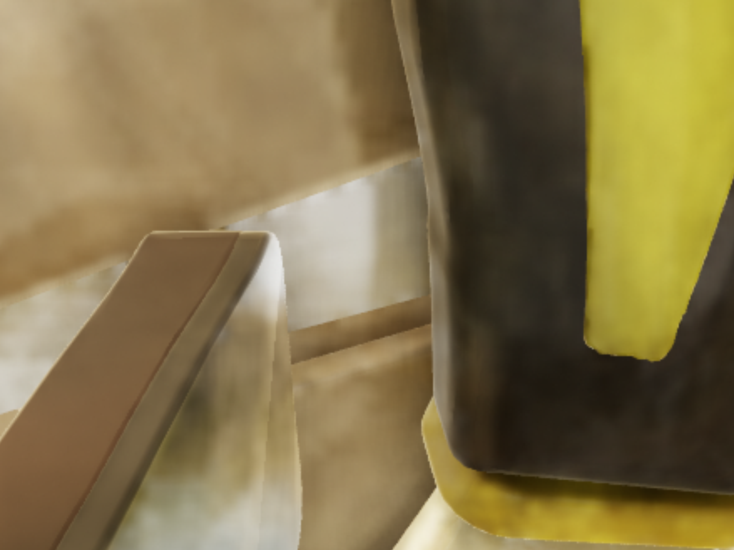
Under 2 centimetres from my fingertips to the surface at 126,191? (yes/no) no
